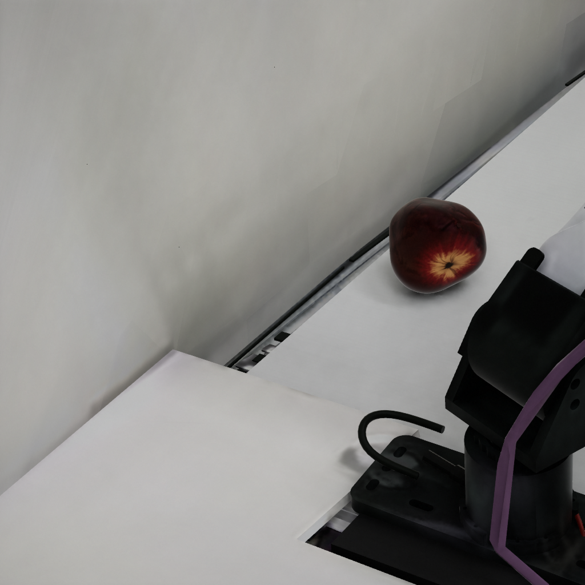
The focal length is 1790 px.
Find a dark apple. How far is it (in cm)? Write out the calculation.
Position in the image: (454, 253)
Edge pixels: (389, 245), (486, 245)
Apparent size = 486 - 389 = 97 px
True size ≈ 7.1 cm
Distance from the camera = focal length * true size / apparent size = 1790 * 7.1 / 97 = 131.0 cm
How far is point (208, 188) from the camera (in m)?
1.240
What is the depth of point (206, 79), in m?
1.204
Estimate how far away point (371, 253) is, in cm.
145.4
